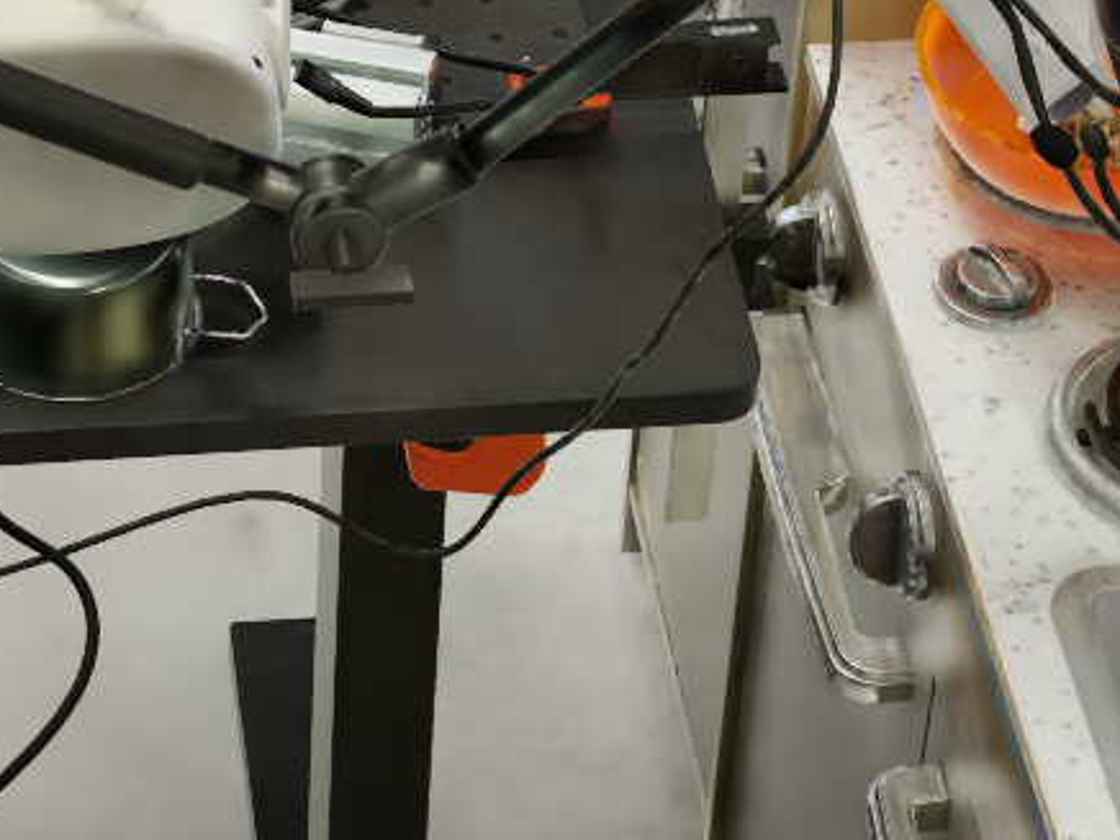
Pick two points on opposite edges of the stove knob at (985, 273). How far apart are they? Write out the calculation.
True size ~ 3.5 cm
Edge pixels: (958, 263), (1032, 292)
Size in the image = sqrt((1032 - 958)**2 + (292 - 263)**2) = 79 px
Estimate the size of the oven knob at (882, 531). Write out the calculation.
True size ~ 4.2 cm
Edge pixels: (882, 488), (882, 585)
Size in the image = 585 - 488 = 97 px
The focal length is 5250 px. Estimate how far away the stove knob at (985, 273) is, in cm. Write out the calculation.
Depth = focal length * true size / size in the image = 5250 * 3.5 / 79 = 232.6 cm
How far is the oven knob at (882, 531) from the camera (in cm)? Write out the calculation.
Depth = focal length * true size / size in the image = 5250 * 4.2 / 97 = 227.3 cm
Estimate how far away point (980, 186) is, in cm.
230.5
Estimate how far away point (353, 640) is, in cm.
233.7
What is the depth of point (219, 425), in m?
1.908
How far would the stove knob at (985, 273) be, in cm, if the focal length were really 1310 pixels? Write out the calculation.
Depth = focal length * true size / size in the image = 1310 * 3.5 / 79 = 58.0 cm
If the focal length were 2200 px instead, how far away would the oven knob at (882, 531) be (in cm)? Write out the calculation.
Depth = focal length * true size / size in the image = 2200 * 4.2 / 97 = 95.3 cm
